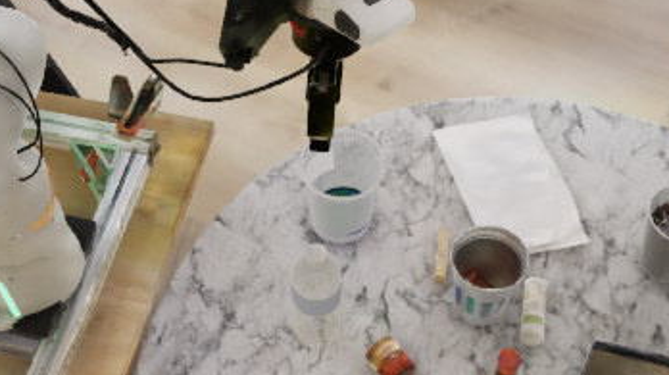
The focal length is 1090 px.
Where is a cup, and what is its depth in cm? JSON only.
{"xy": [504, 252], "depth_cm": 142.3}
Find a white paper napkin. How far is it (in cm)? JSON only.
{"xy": [495, 170], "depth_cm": 160.2}
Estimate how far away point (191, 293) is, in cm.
150.0
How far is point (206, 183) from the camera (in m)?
2.517
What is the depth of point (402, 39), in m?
2.768
